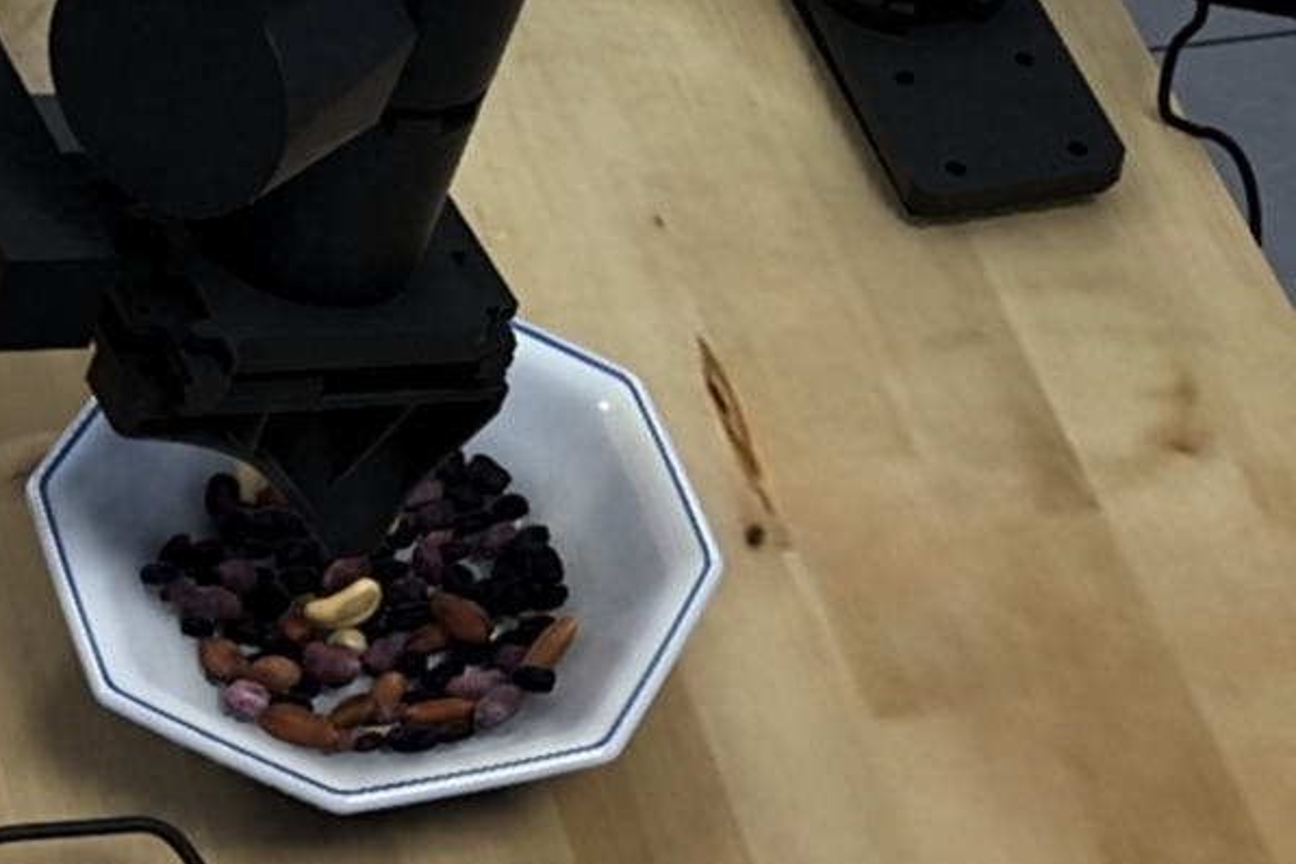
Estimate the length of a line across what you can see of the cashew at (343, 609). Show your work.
Physical size ≈ 1.9 cm
Edges: (312, 624), (379, 592)
Size in the image = sqrt((379 - 312)^2 + (624 - 592)^2) = 74 px
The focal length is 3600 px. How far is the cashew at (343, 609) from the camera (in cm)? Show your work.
Distance = focal length * physical size / size in the image = 3600 * 1.9 / 74 = 92.4 cm
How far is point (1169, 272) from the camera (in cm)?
107.1
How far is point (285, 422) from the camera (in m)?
0.852
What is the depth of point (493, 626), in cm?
93.7
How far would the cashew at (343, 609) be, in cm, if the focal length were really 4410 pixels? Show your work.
Distance = focal length * physical size / size in the image = 4410 * 1.9 / 74 = 113.2 cm
